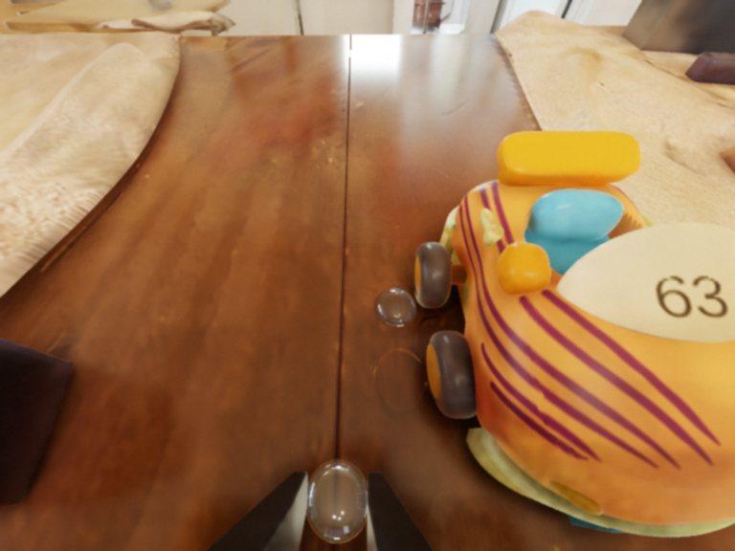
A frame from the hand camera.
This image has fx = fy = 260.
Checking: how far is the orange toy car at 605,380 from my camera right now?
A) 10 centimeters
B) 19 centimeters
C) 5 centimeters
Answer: C) 5 centimeters
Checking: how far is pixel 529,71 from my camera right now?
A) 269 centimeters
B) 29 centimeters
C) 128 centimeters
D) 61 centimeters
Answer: B) 29 centimeters
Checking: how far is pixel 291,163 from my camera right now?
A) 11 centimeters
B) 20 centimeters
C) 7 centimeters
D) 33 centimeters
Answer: B) 20 centimeters
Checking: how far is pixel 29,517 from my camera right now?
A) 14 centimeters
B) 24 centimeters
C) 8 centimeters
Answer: C) 8 centimeters
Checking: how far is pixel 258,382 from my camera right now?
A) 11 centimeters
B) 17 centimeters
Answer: A) 11 centimeters
